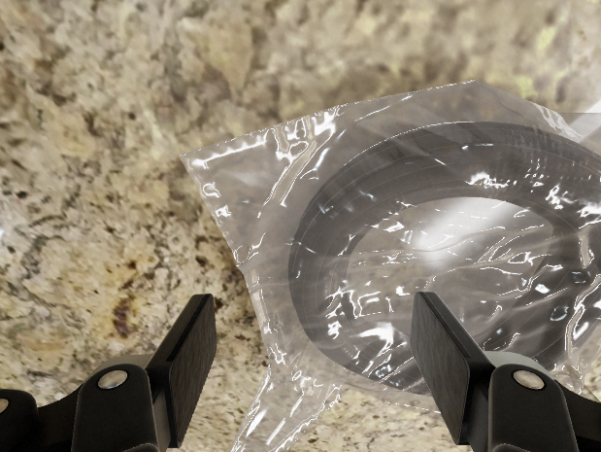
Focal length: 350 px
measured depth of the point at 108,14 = 126mm
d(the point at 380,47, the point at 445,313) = 97mm
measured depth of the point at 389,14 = 124mm
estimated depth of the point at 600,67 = 131mm
